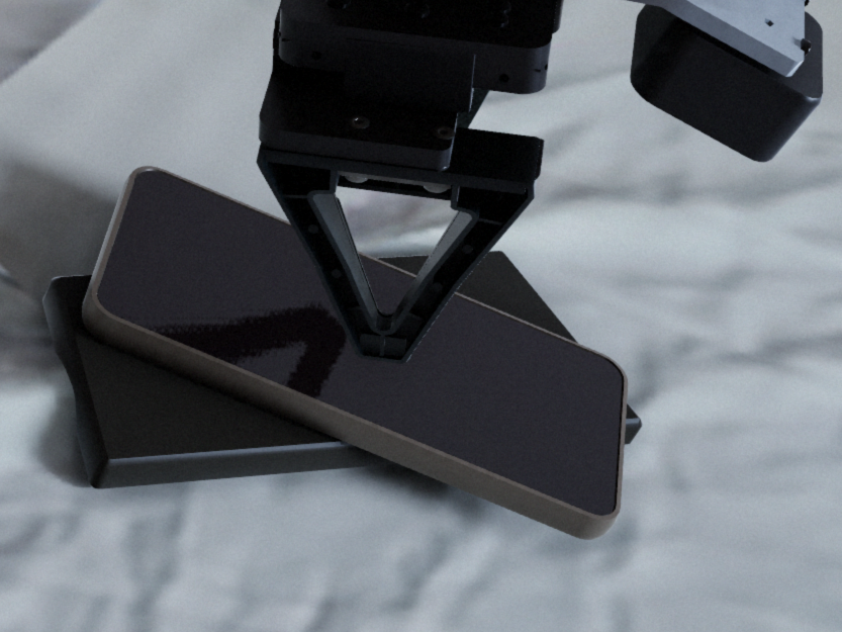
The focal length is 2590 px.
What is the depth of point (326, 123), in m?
0.618
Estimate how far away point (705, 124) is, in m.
0.636
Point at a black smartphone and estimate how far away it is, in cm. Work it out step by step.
Position in the image: (252, 311)
Edge pixels: (103, 242), (623, 459)
Size in pixels = √((623 - 103)² + (459 - 242)²) = 563 px
True size ≈ 16.0 cm
Distance = focal length · true size / size in pixels = 2590 · 16.0 / 563 = 73.6 cm
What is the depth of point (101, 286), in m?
0.709
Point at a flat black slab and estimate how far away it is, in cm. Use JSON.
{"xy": [183, 430], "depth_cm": 69.3}
